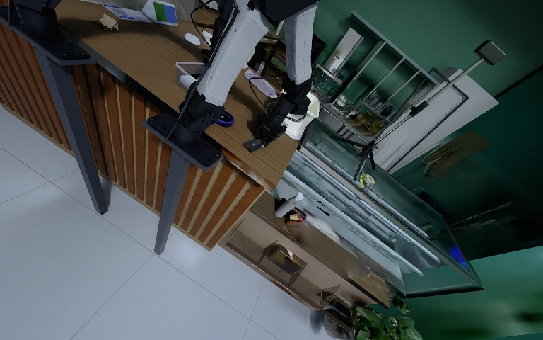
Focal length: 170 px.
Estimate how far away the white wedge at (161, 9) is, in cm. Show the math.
True size ≈ 10.9 cm
Endpoints: (158, 23), (164, 2)
Size in pixels = sqrt((164 - 158)^2 + (23 - 2)^2) = 22 px
Distance from the camera = focal length * true size / size in pixels = 170 * 10.9 / 22 = 84.2 cm
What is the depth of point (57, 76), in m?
0.510
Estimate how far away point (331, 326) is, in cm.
132.8
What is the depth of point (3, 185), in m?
0.982
